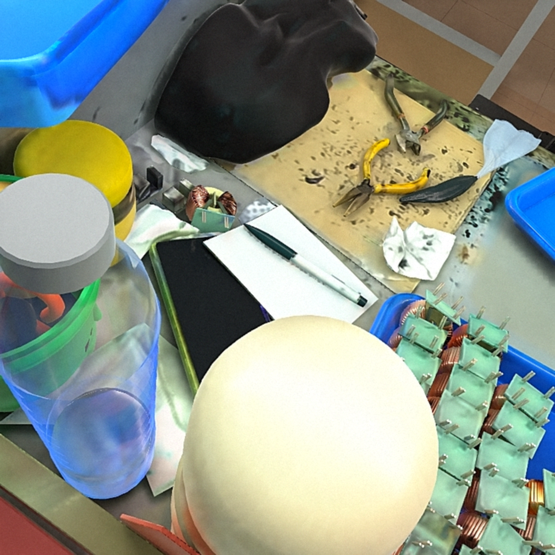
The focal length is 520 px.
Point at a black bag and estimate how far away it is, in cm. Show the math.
Location: (255, 56)
Edges: (203, 22), (319, 122)
Apparent span = √((319 - 203)² + (122 - 22)²) = 153 px
Real span ≈ 14.0 cm
Depth = focal length · real span / apparent span = 520 · 14.0 / 153 = 47.6 cm
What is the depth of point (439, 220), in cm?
53.6
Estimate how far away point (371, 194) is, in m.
0.54
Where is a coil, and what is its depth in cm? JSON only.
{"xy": [212, 204], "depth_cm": 45.8}
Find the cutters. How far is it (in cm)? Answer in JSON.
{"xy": [407, 136], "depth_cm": 58.1}
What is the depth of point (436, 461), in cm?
14.7
